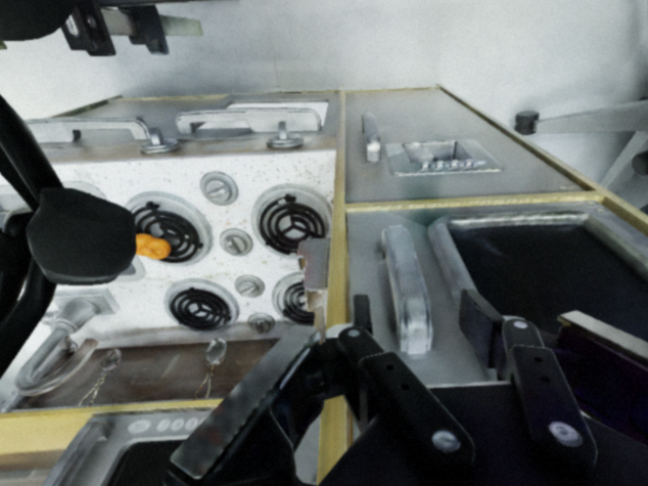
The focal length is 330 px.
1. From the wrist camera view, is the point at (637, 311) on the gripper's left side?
no
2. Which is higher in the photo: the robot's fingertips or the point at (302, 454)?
the robot's fingertips
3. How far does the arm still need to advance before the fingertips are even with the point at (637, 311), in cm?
2.1 centimetres
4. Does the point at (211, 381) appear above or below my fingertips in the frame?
below
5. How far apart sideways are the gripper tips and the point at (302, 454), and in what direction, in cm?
left: 8.7 centimetres
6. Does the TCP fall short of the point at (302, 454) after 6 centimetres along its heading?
yes
